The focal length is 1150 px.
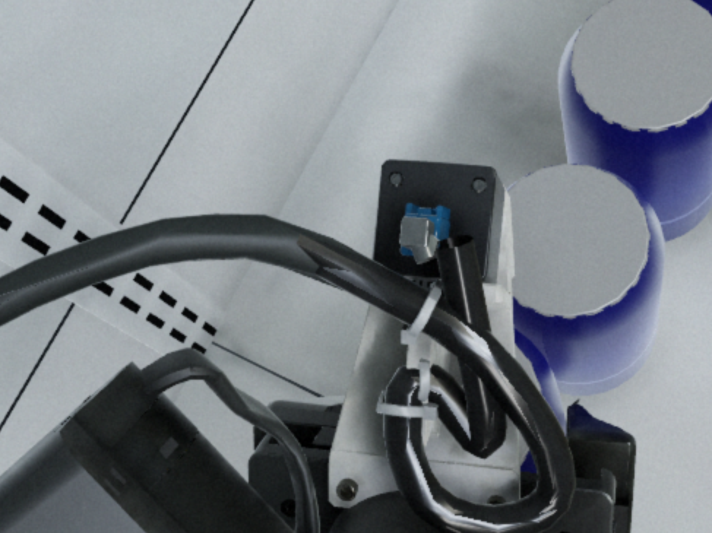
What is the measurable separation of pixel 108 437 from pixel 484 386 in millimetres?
95

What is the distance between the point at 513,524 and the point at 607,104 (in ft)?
0.55

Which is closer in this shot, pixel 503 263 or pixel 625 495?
pixel 503 263

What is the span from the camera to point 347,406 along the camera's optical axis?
30.8 cm

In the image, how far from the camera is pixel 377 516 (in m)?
0.30

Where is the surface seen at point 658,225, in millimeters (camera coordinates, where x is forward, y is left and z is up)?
(385, -103, 14)

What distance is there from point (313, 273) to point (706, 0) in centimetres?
22.2

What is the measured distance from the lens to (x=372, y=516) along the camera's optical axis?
11.68 inches

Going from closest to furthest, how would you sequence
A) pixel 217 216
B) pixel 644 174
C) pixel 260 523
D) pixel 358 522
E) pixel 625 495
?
pixel 260 523 → pixel 217 216 → pixel 358 522 → pixel 625 495 → pixel 644 174

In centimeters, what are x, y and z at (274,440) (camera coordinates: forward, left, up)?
(32.9, 2.3, -4.9)

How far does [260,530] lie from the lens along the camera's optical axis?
9.01 inches

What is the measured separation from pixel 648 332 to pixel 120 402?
0.833 ft

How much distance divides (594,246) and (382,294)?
0.13 metres

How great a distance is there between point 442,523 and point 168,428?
0.274 ft

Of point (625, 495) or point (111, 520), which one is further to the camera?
point (625, 495)

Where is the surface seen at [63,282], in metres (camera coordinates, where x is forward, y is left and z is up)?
(0.260, 0.065, -0.004)

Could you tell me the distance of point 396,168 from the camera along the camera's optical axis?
29.0cm

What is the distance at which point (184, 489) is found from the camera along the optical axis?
0.22 meters

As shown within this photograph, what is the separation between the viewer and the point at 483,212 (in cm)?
28.4

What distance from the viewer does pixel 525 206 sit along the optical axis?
38.5cm

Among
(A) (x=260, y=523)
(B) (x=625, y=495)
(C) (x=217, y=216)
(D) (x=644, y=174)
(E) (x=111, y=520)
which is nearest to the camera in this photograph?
(E) (x=111, y=520)

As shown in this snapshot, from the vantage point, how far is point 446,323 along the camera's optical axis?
10.48 inches

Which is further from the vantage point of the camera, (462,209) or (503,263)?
(503,263)
